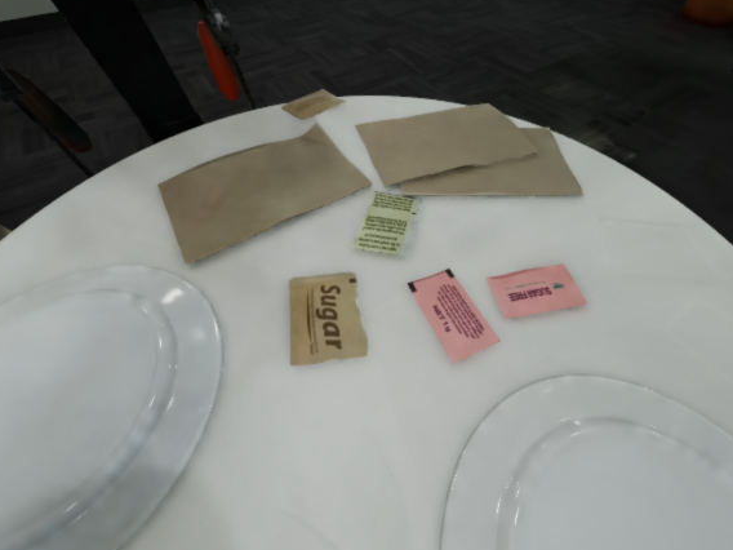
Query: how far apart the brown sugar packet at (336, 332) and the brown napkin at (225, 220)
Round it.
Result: Estimated: 6 inches.
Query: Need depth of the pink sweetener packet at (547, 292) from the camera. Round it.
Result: Estimated at 7 inches.
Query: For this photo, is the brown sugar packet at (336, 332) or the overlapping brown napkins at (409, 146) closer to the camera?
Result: Going with the brown sugar packet.
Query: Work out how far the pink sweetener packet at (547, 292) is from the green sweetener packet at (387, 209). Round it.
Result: About 5 inches, straight-line.
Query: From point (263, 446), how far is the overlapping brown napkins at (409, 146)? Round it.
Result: Looks like 11 inches.
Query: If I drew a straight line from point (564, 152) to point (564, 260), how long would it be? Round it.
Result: Just about 6 inches.
